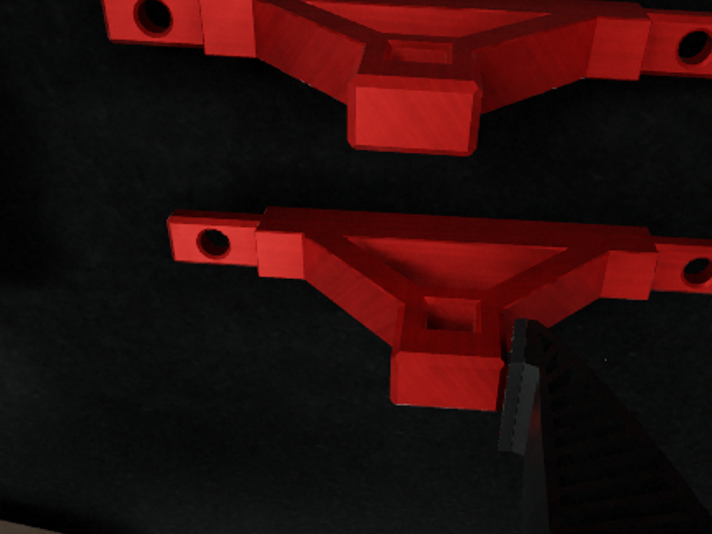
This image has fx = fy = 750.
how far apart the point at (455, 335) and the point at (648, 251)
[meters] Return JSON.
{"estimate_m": 0.046}

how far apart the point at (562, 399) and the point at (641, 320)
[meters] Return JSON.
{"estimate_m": 0.081}

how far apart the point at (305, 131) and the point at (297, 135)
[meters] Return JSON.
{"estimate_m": 0.002}

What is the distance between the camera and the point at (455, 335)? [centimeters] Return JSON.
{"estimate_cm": 11.0}

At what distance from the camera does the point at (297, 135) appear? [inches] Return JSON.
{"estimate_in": 5.9}

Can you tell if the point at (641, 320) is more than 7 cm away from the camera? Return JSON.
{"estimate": true}

